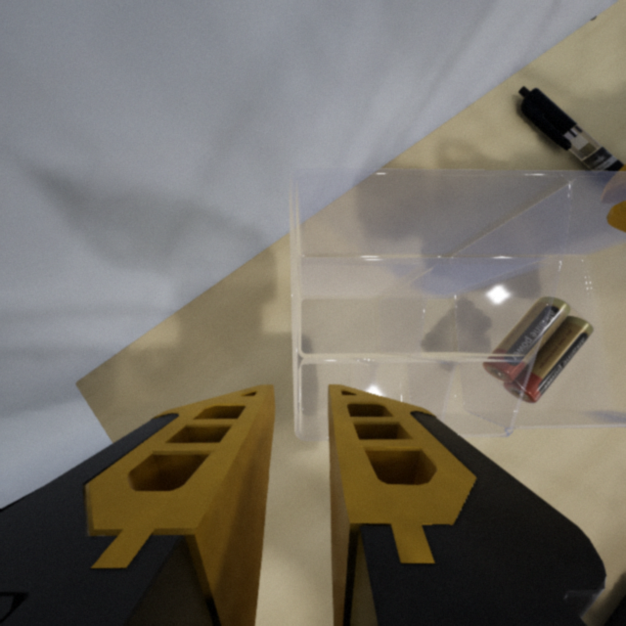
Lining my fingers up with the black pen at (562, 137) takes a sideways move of 19.9 cm right.
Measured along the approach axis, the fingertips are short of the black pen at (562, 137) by 14.8 cm.
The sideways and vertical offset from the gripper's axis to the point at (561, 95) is 21.3 cm right and 15.9 cm up.
